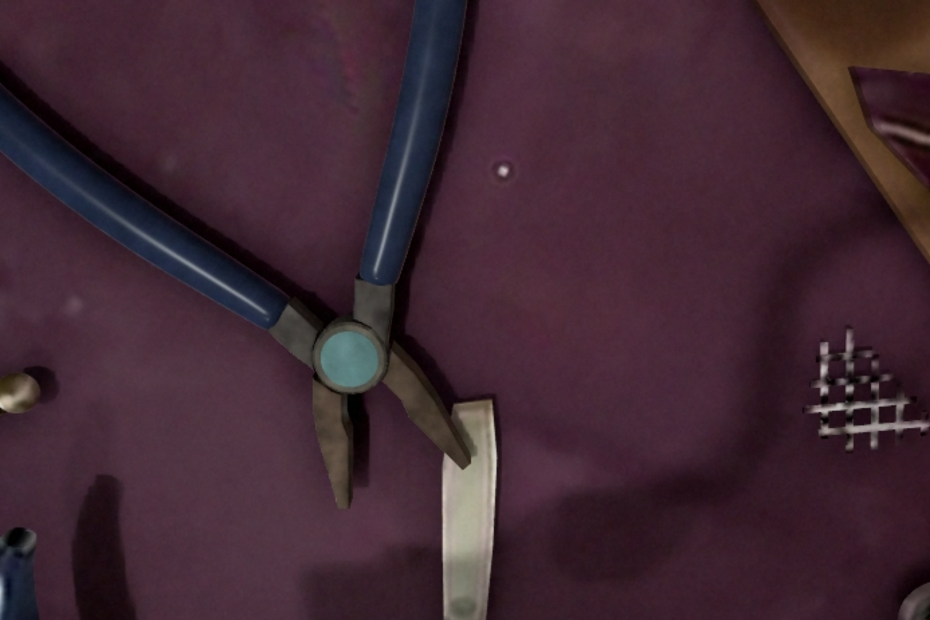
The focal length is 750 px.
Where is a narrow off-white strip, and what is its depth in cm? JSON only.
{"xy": [467, 585], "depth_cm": 19.2}
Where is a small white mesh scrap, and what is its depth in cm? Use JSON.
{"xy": [823, 385], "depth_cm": 17.7}
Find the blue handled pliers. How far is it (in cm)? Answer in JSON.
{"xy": [218, 277], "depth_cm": 16.0}
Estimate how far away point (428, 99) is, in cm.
14.9
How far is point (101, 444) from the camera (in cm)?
18.6
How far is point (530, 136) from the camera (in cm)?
16.4
